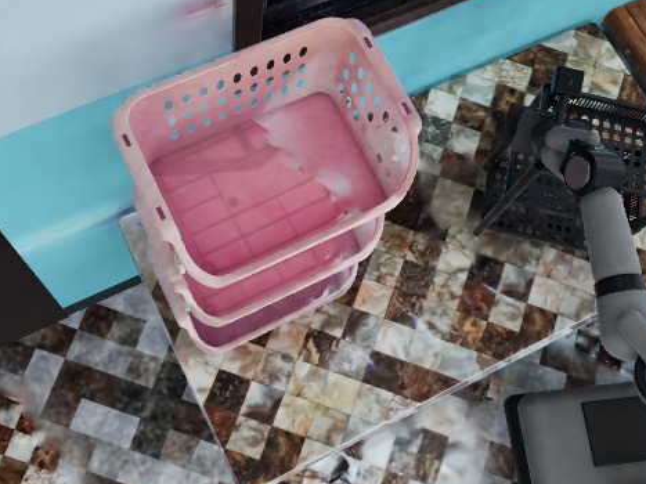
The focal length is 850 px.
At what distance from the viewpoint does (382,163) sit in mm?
1182

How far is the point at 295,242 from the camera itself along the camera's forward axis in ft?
3.860

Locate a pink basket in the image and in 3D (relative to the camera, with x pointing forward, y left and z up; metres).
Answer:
[199,197], at (1.181, 0.171, 0.063)

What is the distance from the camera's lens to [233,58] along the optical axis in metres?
1.061

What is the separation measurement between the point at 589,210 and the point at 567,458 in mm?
1070

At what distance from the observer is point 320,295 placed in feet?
5.501

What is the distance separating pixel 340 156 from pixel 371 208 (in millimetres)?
88

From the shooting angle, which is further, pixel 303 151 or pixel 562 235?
pixel 562 235

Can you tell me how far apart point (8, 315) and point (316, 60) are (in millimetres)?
1137

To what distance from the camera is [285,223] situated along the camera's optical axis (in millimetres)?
1183

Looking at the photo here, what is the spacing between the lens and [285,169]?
120.7 cm

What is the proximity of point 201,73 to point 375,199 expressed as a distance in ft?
1.028

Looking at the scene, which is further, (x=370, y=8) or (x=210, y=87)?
(x=370, y=8)

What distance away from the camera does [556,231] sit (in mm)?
1745

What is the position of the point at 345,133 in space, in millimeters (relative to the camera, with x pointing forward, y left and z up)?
(1234, -32, 158)

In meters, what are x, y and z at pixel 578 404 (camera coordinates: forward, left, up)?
(2.071, -0.613, -0.389)

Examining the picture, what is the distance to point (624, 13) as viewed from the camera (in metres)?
1.953

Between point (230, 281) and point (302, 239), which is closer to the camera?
point (230, 281)
